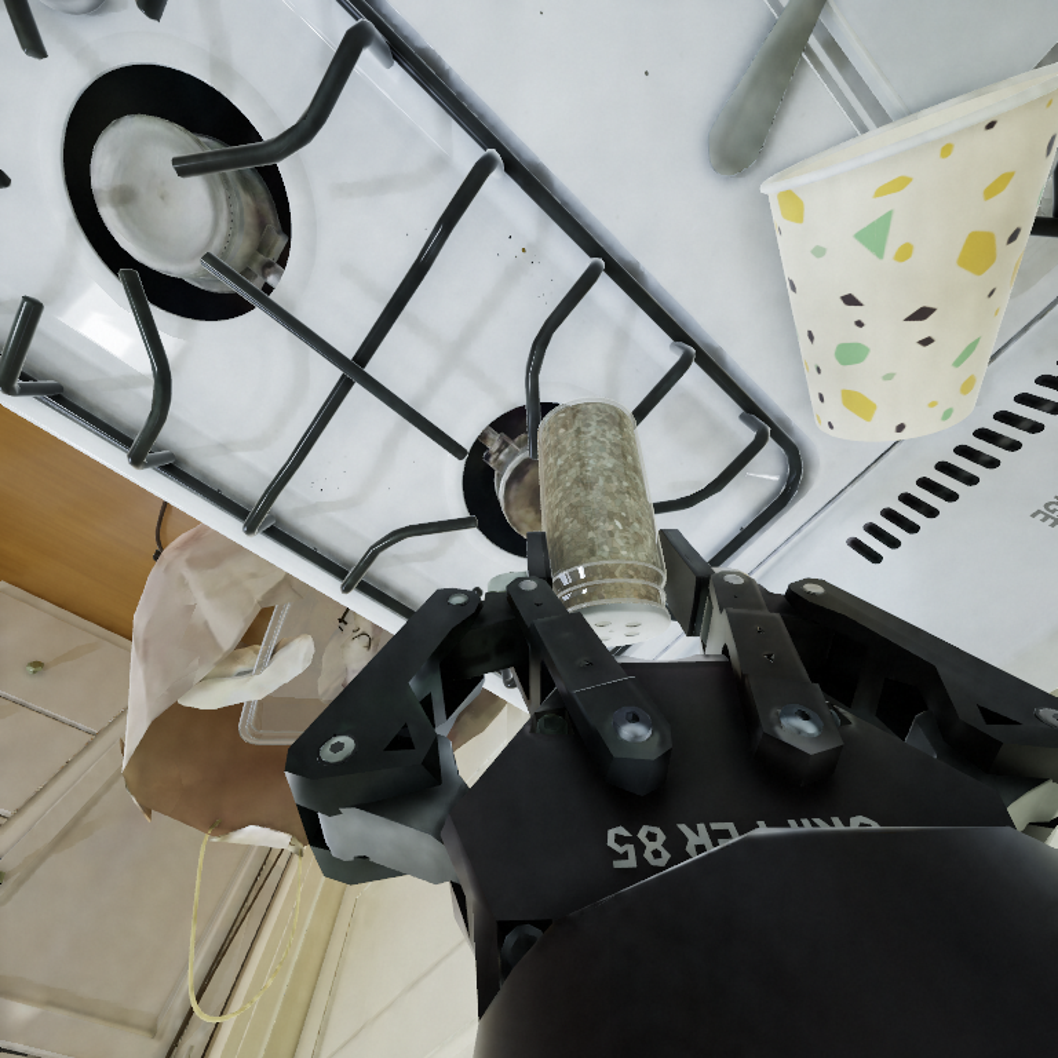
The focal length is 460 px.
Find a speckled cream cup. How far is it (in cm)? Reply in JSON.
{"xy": [891, 303], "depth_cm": 16.9}
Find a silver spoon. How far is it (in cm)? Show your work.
Location: (737, 115)
Endpoints: (743, 73), (784, 93)
Span in pixels = sqrt((784 - 743)^2 + (93 - 73)^2) = 46 px
Actual span: about 1.9 cm
Distance = focal length * actual span / span in pixels = 460 * 1.9 / 46 = 19.0 cm
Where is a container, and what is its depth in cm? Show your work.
Location: (576, 463)
Endpoints: (541, 517), (651, 499)
Span in pixels = sqrt((651 - 541)^2 + (517 - 499)^2) = 111 px
Actual span: about 4.0 cm
Distance = focal length * actual span / span in pixels = 460 * 4.0 / 111 = 16.6 cm
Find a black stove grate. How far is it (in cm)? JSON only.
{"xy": [365, 24], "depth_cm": 16.4}
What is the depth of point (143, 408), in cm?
25.4
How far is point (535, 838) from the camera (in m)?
0.064
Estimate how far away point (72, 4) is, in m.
0.189
